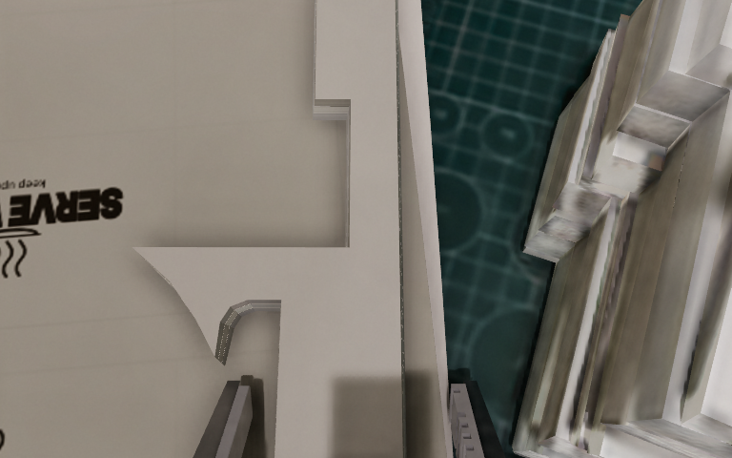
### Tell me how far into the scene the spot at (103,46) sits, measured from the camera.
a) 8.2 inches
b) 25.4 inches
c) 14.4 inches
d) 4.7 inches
a)

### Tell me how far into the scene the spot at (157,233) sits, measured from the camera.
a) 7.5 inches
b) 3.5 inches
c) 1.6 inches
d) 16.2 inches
a)

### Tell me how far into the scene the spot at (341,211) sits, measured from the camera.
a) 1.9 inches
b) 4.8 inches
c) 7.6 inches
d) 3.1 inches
c)

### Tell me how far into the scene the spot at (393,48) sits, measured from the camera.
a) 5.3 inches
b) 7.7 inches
b)

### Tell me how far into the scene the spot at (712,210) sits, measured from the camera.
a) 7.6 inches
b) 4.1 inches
b)

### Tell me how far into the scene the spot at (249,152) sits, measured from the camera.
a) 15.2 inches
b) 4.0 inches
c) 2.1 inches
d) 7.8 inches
d)

